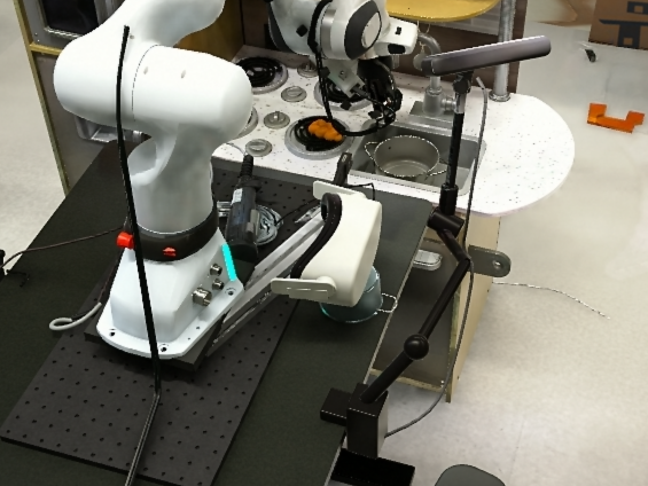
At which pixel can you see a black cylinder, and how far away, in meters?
[246,230], 1.578 meters

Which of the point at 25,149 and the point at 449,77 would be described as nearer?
the point at 449,77

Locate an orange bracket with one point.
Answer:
(602, 119)

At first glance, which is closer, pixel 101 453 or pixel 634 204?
pixel 101 453

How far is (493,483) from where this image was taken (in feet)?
4.122

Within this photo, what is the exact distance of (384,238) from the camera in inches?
65.01

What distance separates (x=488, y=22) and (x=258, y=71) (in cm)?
50.4

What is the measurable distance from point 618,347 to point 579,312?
133 millimetres

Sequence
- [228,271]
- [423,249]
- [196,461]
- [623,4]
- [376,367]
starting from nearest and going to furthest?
[196,461]
[228,271]
[423,249]
[376,367]
[623,4]

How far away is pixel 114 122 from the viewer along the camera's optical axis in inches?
50.19

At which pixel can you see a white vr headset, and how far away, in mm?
[318,274], 1405 mm

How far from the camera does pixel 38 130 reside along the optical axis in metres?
3.063

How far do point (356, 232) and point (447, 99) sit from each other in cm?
71.5

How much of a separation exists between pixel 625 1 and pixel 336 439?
2.253 meters

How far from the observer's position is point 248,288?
1.525 meters

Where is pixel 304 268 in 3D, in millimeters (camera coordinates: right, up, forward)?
(-26, -35, 1409)

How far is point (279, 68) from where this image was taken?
87.61 inches

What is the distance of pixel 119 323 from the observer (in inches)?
55.98

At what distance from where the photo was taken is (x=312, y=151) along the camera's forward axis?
202.1 centimetres

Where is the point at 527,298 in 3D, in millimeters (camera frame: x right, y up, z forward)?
(492, -135, 2511)
